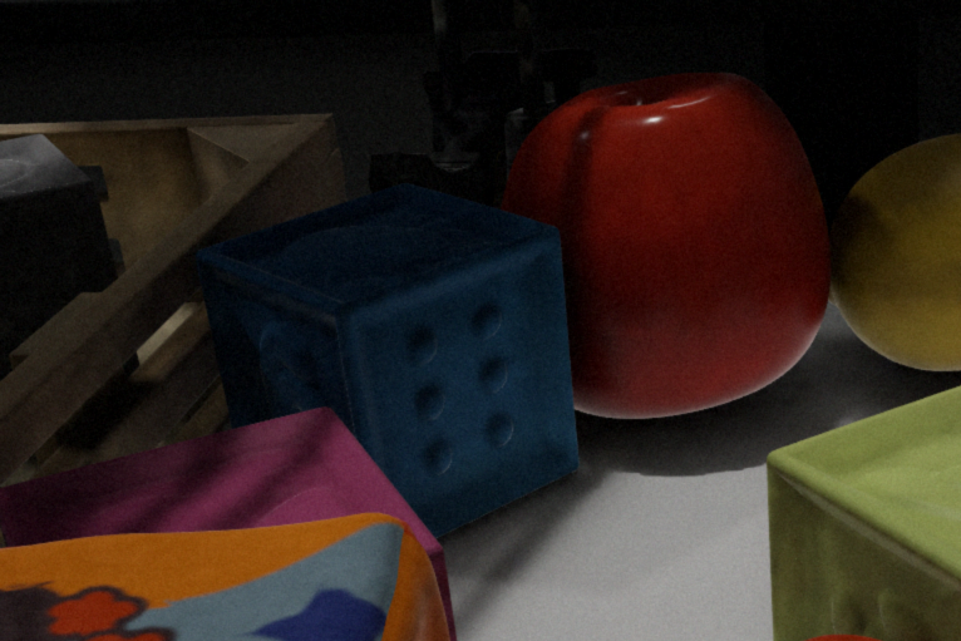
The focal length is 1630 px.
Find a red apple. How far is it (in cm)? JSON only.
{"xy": [730, 265], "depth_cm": 33.6}
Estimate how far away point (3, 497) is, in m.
0.243
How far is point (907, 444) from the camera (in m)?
0.245
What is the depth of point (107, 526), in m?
0.238
